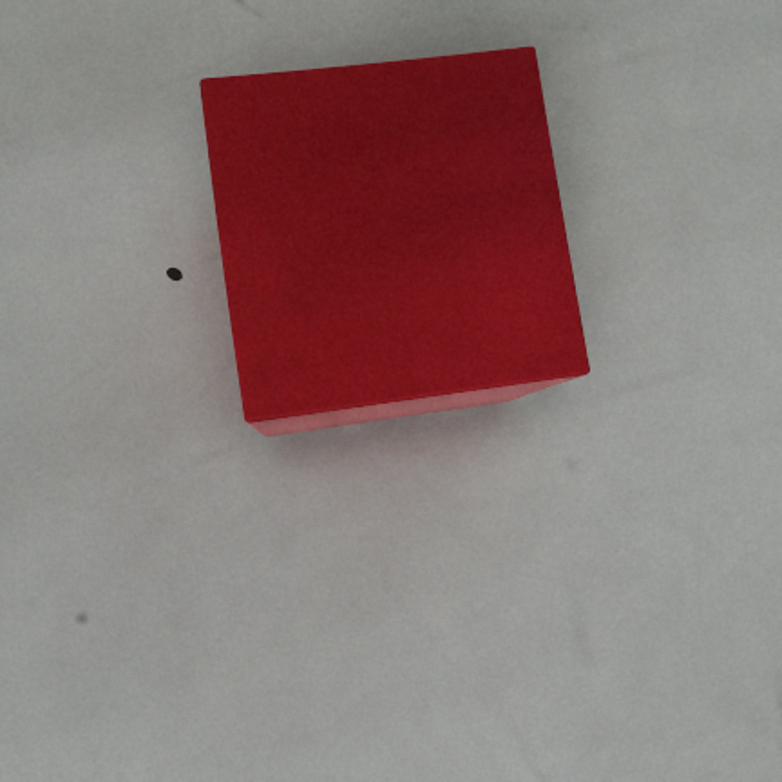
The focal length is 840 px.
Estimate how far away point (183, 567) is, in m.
0.163
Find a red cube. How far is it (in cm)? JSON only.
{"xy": [440, 196], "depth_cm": 12.2}
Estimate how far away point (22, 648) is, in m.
0.159
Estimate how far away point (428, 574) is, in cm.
16.7
